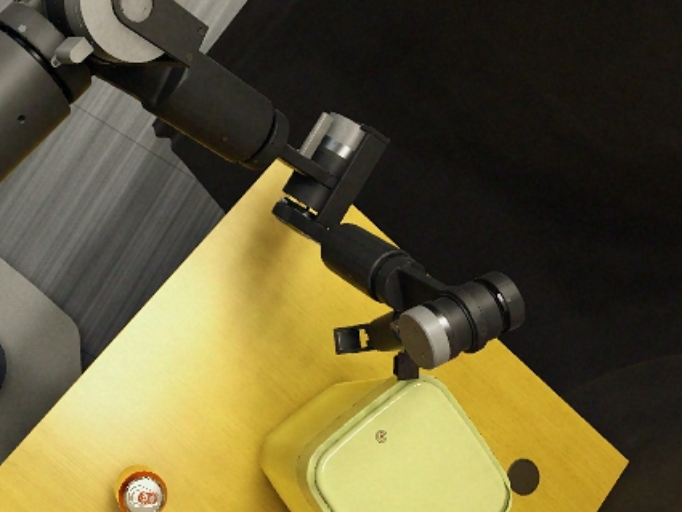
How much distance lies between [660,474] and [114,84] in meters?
1.037

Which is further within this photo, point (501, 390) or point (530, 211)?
point (530, 211)

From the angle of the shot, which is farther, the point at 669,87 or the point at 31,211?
the point at 31,211

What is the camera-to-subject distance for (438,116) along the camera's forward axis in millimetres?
1440

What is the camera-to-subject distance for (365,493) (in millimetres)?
940

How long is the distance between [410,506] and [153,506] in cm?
33.7

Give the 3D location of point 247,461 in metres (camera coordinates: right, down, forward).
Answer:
(-0.139, 0.306, 1.193)

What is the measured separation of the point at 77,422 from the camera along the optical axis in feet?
3.681

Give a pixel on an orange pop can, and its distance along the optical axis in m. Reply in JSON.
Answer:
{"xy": [148, 496], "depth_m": 1.034}

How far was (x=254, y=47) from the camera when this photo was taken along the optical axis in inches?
65.78

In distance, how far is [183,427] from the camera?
3.838 feet

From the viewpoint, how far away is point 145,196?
1.951 meters

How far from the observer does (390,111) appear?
5.003ft

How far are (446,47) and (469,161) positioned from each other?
0.297m

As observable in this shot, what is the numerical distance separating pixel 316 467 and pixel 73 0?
57.0 centimetres

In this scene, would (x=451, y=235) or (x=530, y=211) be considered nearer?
(x=530, y=211)

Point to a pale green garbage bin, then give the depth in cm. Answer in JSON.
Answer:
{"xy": [347, 483], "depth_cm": 93.4}

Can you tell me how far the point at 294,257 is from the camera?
1.265m

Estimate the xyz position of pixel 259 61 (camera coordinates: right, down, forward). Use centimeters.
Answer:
(-17.0, -40.2, 167.7)
